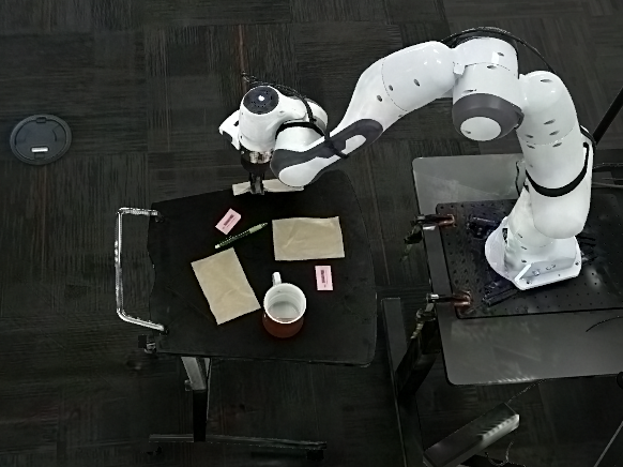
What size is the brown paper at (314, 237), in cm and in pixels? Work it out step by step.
True span ≈ 16.3 cm
Edge pixels: (274, 240), (342, 236)
Span in pixels = √((342 - 274)² + (240 - 236)²) = 68 px
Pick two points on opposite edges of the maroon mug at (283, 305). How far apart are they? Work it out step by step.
True span ≈ 12.6 cm
Edge pixels: (278, 337), (288, 283)
Span in pixels = √((288 - 278)² + (337 - 283)²) = 55 px
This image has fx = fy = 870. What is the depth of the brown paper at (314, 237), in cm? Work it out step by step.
Distance from the camera = focal length · true span / span in pixels = 870 · 16.3 / 68 = 208.5 cm
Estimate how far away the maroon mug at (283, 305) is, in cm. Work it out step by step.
Distance from the camera = focal length · true span / span in pixels = 870 · 12.6 / 55 = 199.3 cm
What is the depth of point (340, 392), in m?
2.909
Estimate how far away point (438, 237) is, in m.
2.109
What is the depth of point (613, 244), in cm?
210.4
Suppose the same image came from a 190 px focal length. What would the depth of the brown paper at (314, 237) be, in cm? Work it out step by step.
Distance from the camera = focal length · true span / span in pixels = 190 · 16.3 / 68 = 45.5 cm
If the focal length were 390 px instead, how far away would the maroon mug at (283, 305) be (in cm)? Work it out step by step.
Distance from the camera = focal length · true span / span in pixels = 390 · 12.6 / 55 = 89.3 cm
